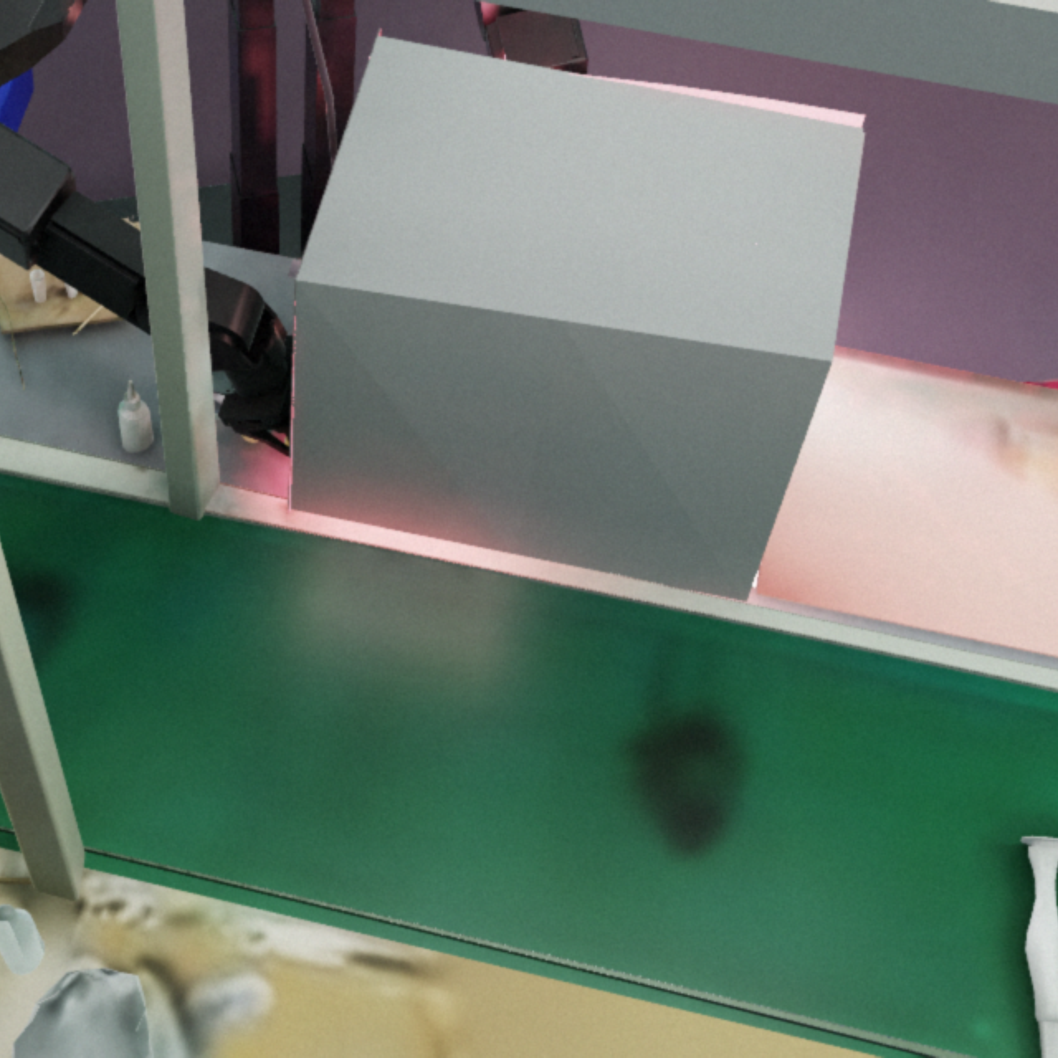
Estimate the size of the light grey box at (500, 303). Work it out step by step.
Real size ≈ 44.7 cm
Edge pixels: (299, 268), (831, 362)
Size in pixels = √((831 - 299)² + (362 - 268)²) = 540 px
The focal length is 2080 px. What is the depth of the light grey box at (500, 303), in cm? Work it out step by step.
Distance = focal length · real size / size in pixels = 2080 · 44.7 / 540 = 172.2 cm
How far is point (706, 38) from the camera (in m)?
0.83
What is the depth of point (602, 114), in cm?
185.1
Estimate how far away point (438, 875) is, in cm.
185.8
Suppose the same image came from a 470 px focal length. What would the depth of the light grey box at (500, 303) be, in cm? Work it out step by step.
Distance = focal length · real size / size in pixels = 470 · 44.7 / 540 = 38.9 cm
